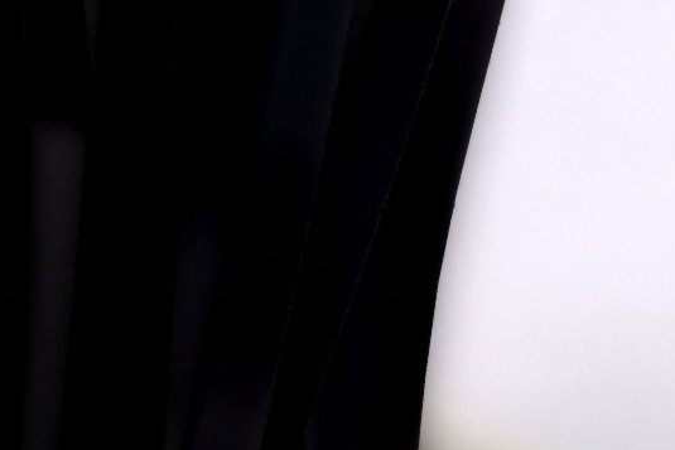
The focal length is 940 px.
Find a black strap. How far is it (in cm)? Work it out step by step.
Pixel: (276, 119)
Edges: (215, 289), (291, 305)
Size in pixels = √((291 − 215)² + (305 − 289)²) = 78 px
True size ≈ 1.7 cm
Depth = focal length × true size / size in pixels = 940 × 1.7 / 78 = 20.5 cm
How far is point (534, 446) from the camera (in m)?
0.230
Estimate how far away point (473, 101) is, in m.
0.222
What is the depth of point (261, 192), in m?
0.211
